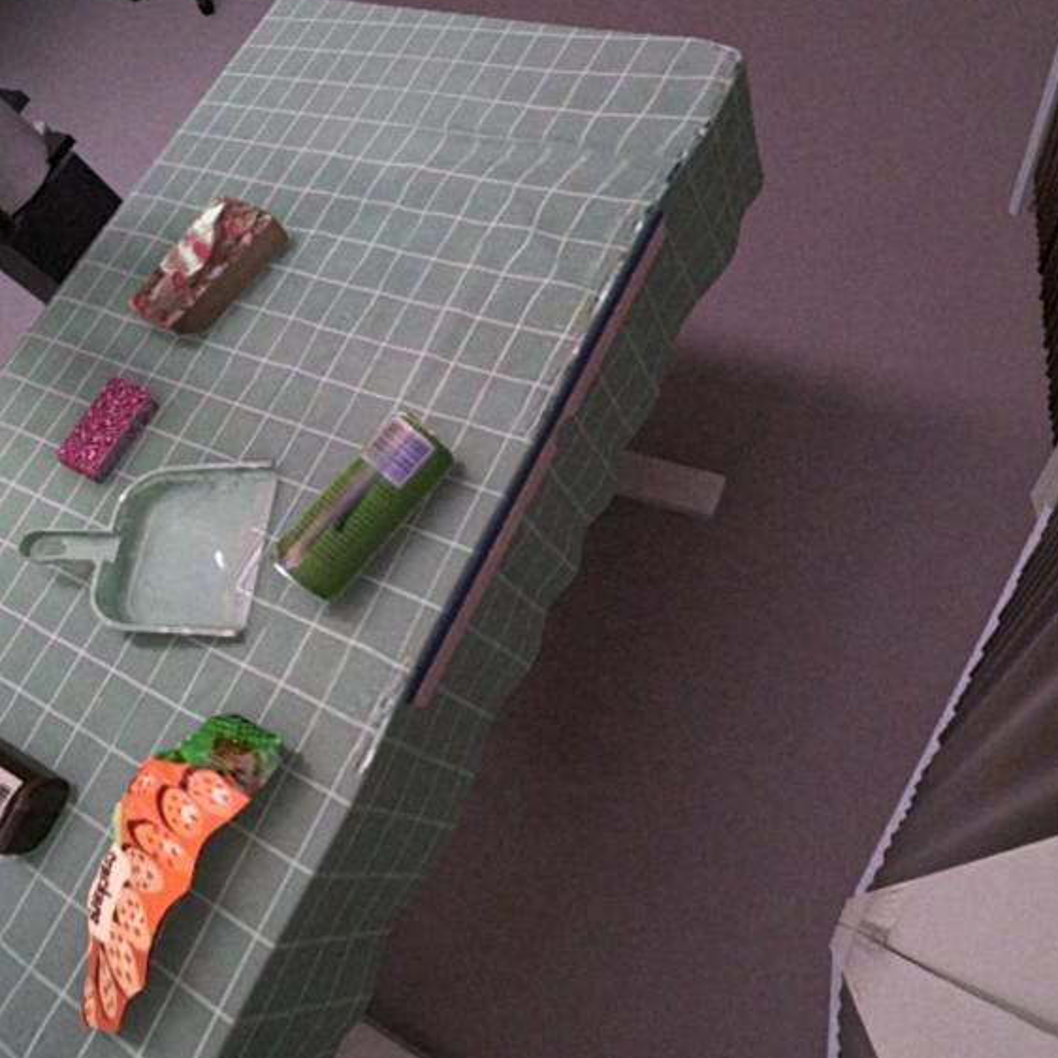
Question: How wide is the green drink can, for grasping purposes in inches?
Answer: 2.3in

Question: Camera-to-brown patterned box range in inches?
Answer: 31.0in

Question: Is the green drink can or is the light green dustpan the farther one from the camera?
Answer: the light green dustpan

Question: Figure out the length of the green drink can. Measure in inches.
Answer: 5.7in

